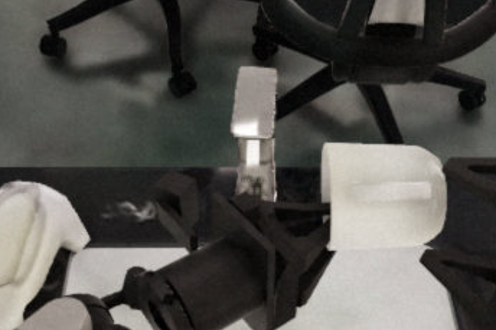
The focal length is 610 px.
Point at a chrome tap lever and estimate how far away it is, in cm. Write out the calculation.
Pixel: (255, 123)
Edge pixels: (235, 100), (275, 104)
Size in the image = √((275 - 235)² + (104 - 100)²) = 40 px
Real size ≈ 3.9 cm
Distance = focal length · real size / size in the image = 610 · 3.9 / 40 = 59.5 cm
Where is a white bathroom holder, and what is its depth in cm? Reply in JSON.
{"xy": [33, 270], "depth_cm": 61.6}
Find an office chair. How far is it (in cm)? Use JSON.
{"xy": [183, 79], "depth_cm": 159.0}
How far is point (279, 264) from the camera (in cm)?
41.4
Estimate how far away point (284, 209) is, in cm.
45.3
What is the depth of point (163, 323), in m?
0.415
